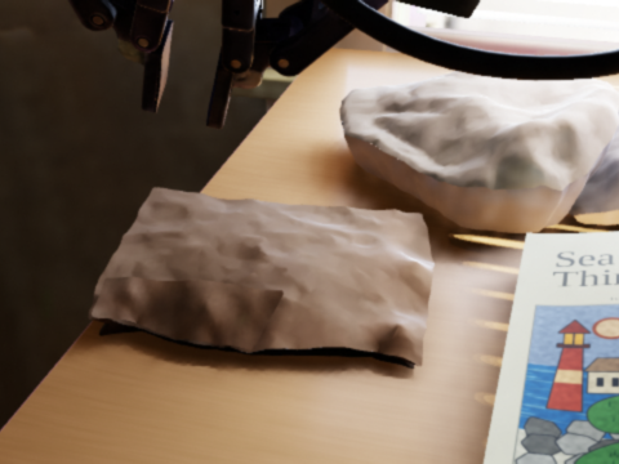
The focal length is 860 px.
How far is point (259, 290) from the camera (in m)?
0.404
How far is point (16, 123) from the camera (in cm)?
101.3
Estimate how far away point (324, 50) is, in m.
0.323
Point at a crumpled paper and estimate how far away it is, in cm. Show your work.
Pixel: (263, 249)
Edge pixels: (108, 262), (430, 292)
Apparent size = sqrt((430 - 108)^2 + (292 - 262)^2) = 323 px
Actual size: about 16.2 cm
Depth = focal length * actual size / apparent size = 860 * 16.2 / 323 = 43.1 cm
